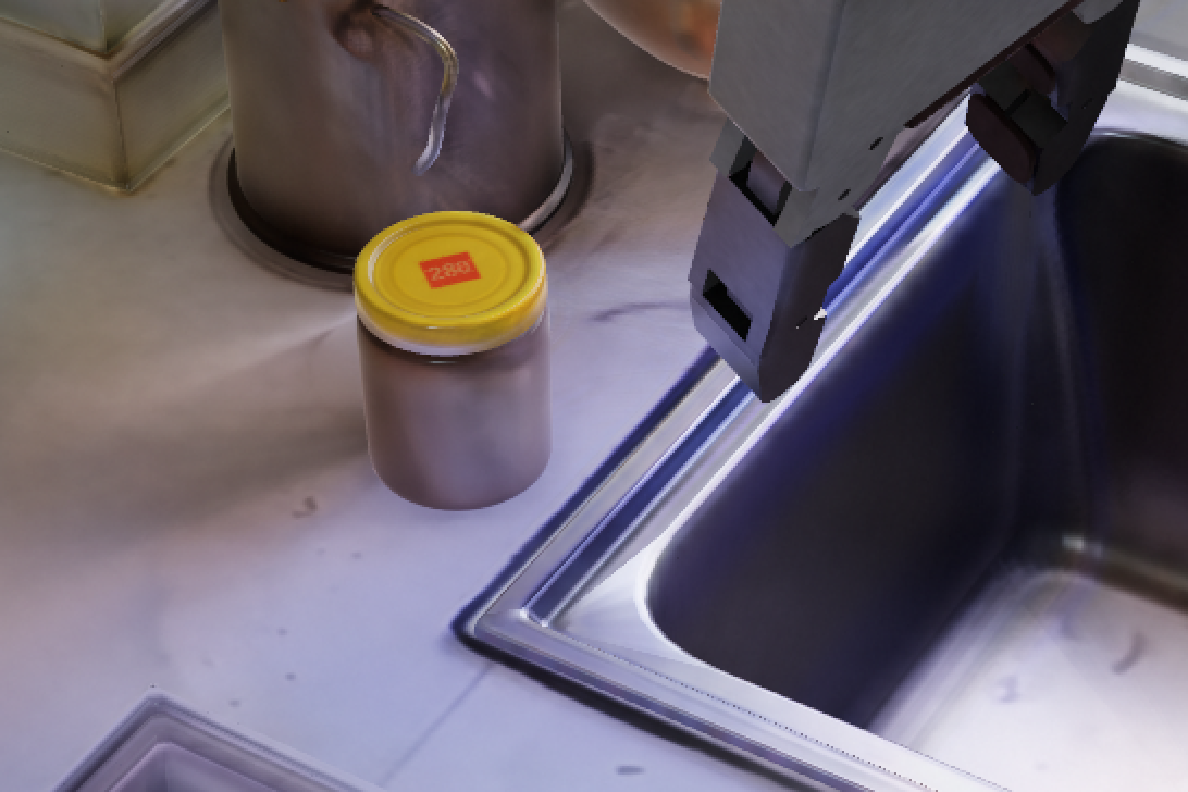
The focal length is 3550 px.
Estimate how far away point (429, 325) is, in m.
1.195
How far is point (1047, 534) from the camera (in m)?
1.543
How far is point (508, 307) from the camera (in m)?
1.202
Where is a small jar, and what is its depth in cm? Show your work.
Position in the image: (455, 425)
Edge pixels: (365, 416), (552, 403)
Span in pixels = √((552 - 365)² + (416 - 403)²) = 187 px
Physical span ≈ 6.5 cm
Depth = focal length · physical span / span in pixels = 3550 · 6.5 / 187 = 123.4 cm
